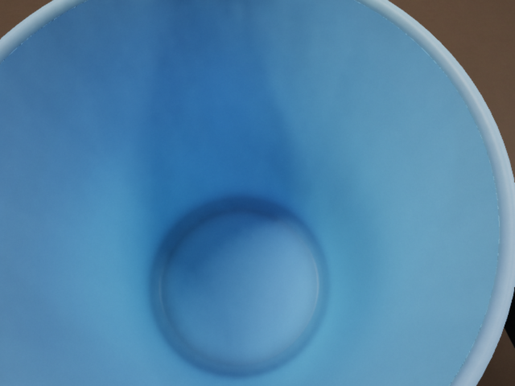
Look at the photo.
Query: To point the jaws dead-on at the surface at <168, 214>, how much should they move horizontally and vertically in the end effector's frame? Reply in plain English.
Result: Go 2.1cm left and 2.5cm down.
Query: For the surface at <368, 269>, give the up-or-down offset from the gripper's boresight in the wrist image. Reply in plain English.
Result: 1.9cm down relative to the gripper axis.
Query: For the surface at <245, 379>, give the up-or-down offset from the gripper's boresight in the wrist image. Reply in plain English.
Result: 5.6cm down relative to the gripper axis.
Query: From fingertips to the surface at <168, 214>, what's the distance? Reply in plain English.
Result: It's 5.3cm.
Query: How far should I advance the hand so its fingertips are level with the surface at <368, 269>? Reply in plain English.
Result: The surface at <368, 269>: 1.0cm.
